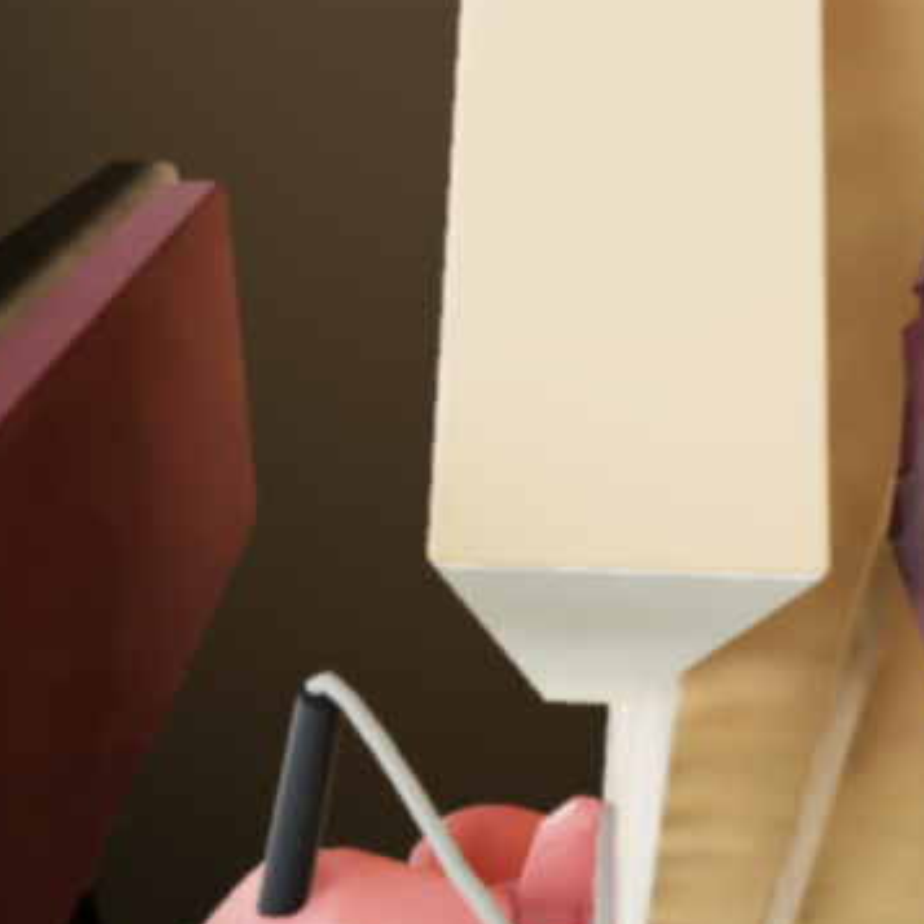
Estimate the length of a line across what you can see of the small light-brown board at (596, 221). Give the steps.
Physical size ≈ 1.8 cm
Edges: (447, 221), (825, 221)
Apparent size = 825 - 447 = 378 px
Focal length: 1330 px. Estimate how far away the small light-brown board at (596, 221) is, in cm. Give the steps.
Distance = focal length * physical size / apparent size = 1330 * 1.8 / 378 = 6.3 cm
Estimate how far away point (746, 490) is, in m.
0.062
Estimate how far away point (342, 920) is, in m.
0.379
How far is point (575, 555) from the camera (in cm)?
6.1
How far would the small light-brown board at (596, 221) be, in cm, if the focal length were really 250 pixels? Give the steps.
Distance = focal length * physical size / apparent size = 250 * 1.8 / 378 = 1.2 cm
